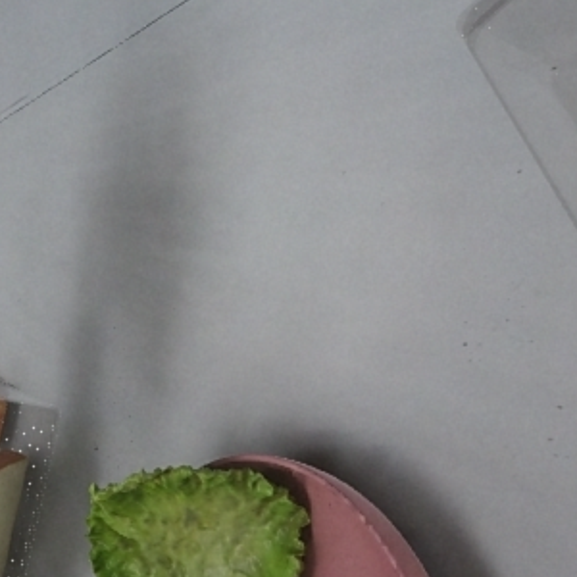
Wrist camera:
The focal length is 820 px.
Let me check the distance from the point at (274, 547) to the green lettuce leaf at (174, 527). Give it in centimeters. about 4.9cm
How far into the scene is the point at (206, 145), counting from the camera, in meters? about 0.487m
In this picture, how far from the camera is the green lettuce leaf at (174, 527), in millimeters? about 388mm
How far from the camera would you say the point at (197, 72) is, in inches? about 20.0in
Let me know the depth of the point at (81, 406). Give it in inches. about 20.9in
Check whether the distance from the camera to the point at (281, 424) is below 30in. yes
